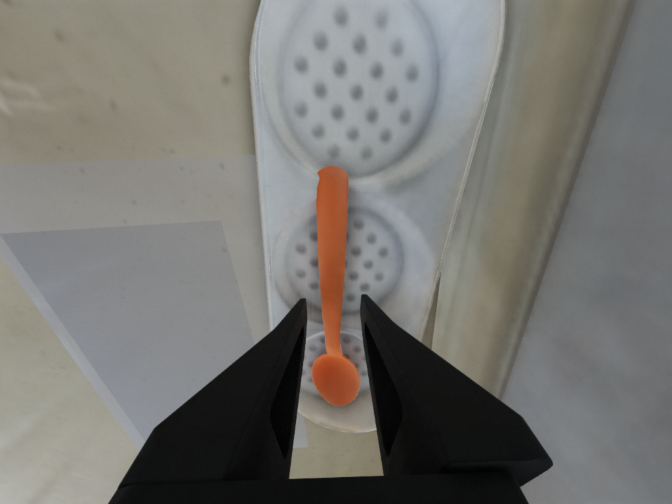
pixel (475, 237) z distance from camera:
11cm
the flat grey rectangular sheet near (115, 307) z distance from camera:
12cm
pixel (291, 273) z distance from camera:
13cm
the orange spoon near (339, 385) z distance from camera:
16cm
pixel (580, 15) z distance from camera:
6cm
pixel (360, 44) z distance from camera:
9cm
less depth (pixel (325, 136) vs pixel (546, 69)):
pixel (546, 69)
